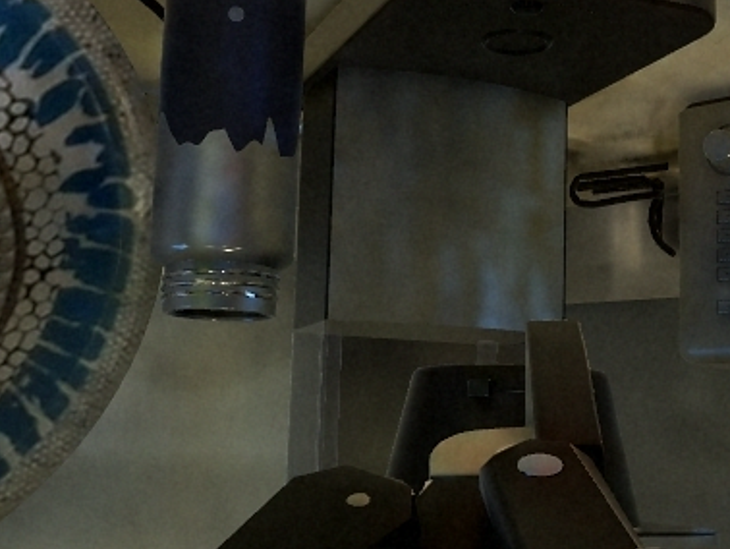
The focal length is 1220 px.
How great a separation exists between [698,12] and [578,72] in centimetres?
11.5

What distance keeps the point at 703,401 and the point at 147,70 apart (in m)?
0.62

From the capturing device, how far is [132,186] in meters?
0.75

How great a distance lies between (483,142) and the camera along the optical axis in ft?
2.46

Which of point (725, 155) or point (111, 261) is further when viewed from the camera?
point (725, 155)

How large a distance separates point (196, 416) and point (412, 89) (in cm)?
36.2

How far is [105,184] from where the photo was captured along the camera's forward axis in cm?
74.2

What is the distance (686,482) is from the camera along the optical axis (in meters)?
1.17

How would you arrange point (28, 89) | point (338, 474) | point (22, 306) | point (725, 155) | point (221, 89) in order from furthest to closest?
1. point (725, 155)
2. point (22, 306)
3. point (28, 89)
4. point (221, 89)
5. point (338, 474)

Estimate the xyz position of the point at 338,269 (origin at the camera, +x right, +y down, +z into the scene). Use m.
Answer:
(-0.015, -0.003, 0.720)

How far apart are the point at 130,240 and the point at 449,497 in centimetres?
65.6

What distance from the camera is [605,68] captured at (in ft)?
2.35

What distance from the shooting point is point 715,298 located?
86.0 centimetres

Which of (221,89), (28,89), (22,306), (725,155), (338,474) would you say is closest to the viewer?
(338,474)

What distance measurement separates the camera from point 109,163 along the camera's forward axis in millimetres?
736

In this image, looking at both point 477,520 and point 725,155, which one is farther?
point 725,155

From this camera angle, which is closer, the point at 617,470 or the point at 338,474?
the point at 338,474

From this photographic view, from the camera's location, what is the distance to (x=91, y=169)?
2.404ft

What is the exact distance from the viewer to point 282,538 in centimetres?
11.2

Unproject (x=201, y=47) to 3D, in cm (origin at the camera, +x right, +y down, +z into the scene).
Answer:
(-8.1, -11.2, 61.2)

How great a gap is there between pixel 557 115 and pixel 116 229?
0.29m

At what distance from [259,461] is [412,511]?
0.92 meters

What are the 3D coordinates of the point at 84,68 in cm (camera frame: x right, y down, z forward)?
(-15.7, -11.6, 69.8)
